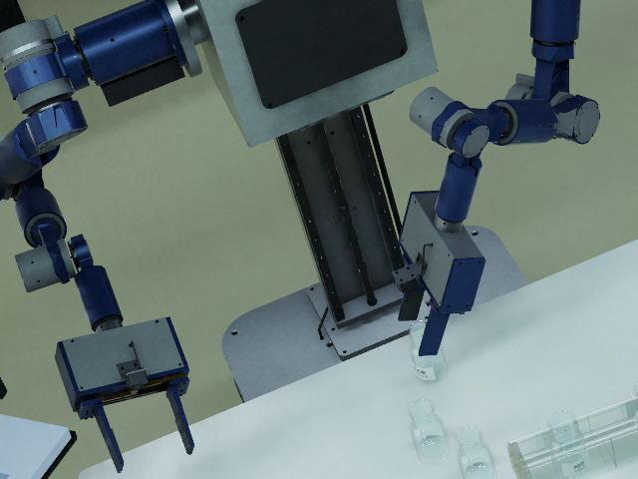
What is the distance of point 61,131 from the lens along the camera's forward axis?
2.535 meters

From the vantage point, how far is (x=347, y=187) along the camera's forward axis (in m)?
3.124

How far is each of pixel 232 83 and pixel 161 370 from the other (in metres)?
0.387

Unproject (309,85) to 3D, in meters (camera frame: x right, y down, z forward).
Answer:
(-0.013, -0.205, 2.611)

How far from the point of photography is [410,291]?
261.0 centimetres

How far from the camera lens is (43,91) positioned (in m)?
2.535

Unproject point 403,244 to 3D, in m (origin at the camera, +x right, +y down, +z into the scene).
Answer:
(0.111, 0.007, 2.592)

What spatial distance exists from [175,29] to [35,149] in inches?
10.45

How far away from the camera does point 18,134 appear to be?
2644mm

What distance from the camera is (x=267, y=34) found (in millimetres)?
2541

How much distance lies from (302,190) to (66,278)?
55.4 cm

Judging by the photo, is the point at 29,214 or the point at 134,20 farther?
the point at 29,214

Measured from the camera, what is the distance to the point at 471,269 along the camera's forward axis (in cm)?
246.7

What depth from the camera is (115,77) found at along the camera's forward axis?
101.29 inches

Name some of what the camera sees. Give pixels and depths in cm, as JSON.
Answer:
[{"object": "clear reagent bottle", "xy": [425, 418], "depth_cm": 249.3}]

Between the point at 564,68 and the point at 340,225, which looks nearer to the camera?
the point at 564,68

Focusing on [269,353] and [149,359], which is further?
[269,353]

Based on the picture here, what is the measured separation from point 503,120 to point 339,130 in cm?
57.9
